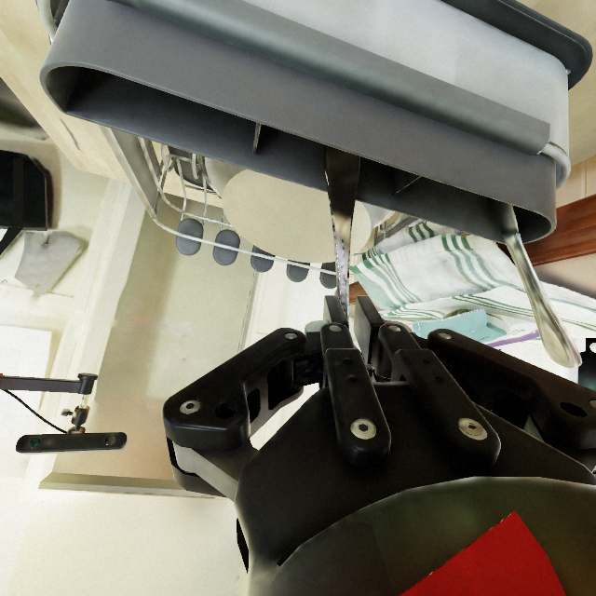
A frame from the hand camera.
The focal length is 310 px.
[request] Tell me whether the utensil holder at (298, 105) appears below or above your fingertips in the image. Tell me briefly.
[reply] The utensil holder at (298, 105) appears above the fingertips in the image.
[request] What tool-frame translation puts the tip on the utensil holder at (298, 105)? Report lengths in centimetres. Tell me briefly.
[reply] Estimate: 2.6 cm left, 10.1 cm up and 1.5 cm forward.
